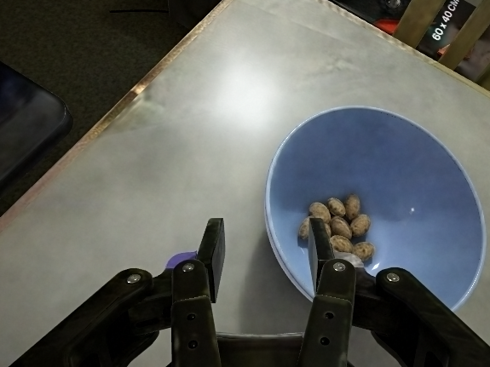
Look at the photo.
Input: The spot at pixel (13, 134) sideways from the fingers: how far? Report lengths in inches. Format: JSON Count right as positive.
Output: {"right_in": -8.6}
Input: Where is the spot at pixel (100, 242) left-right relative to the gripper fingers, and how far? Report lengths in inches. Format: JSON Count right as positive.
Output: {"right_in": -4.8}
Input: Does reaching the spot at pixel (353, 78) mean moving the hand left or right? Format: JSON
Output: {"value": "right"}
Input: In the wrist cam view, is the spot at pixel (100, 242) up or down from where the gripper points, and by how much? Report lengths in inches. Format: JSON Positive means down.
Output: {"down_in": 1.9}
